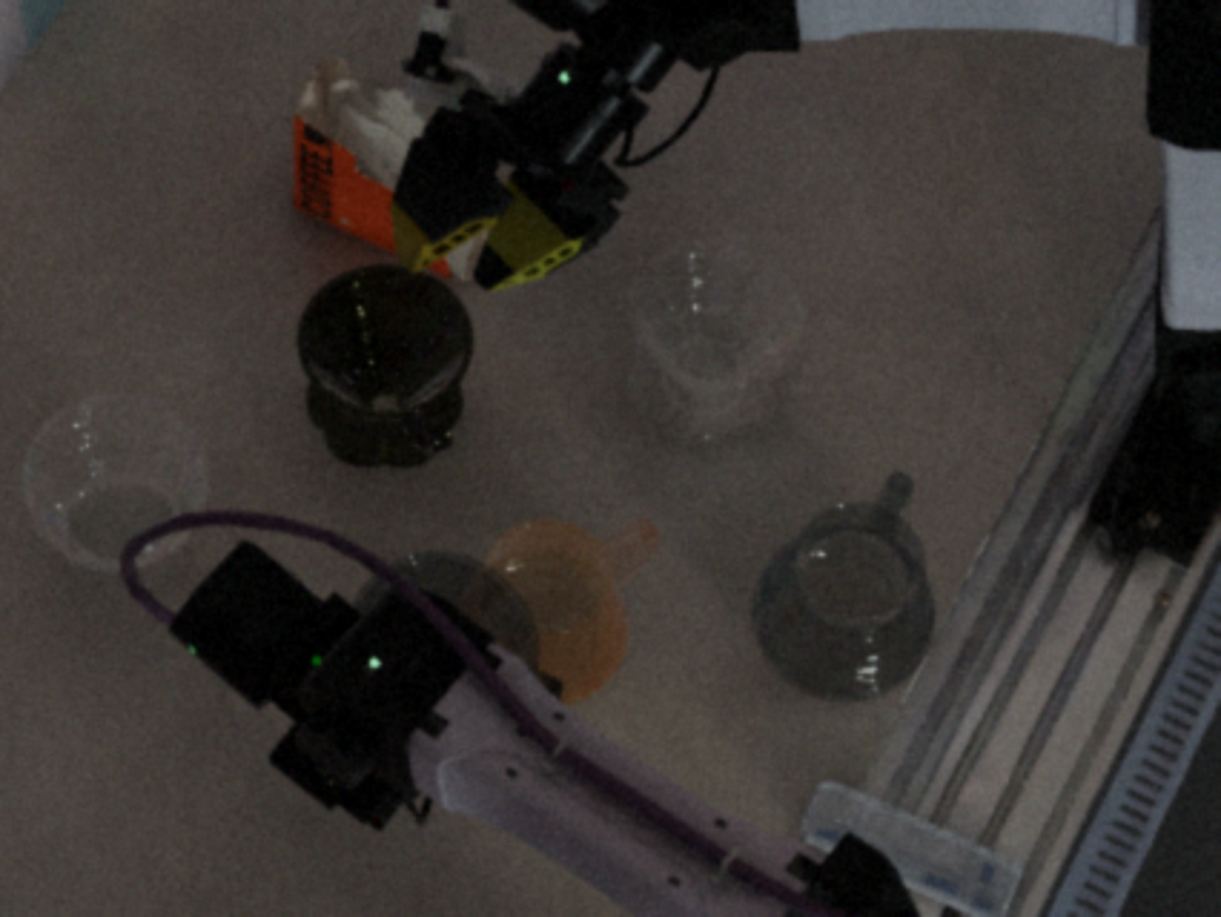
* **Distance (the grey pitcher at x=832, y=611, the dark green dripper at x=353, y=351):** 33 centimetres
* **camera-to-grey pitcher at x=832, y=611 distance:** 181 centimetres
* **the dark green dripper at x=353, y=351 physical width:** 10 centimetres
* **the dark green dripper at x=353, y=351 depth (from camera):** 185 centimetres
